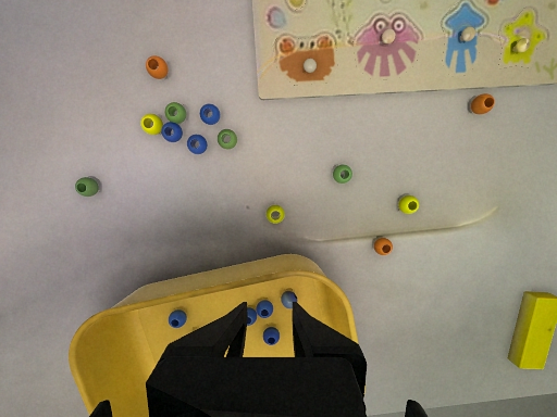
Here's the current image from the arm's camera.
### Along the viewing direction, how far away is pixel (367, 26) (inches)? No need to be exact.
roughly 9 in

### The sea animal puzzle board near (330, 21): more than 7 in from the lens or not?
yes

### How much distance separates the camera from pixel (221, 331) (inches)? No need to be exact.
roughly 4 in

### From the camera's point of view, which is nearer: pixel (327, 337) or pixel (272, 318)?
pixel (327, 337)

